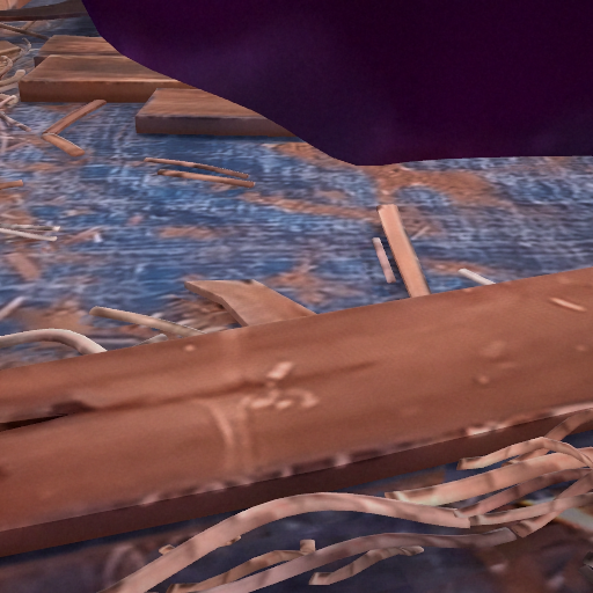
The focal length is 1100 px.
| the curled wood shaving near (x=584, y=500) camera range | 0.267 metres |
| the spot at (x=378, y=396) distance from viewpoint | 0.306 metres |
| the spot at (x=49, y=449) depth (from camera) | 0.286 metres |
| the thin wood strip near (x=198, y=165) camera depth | 0.499 metres |
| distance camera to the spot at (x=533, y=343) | 0.330 metres |
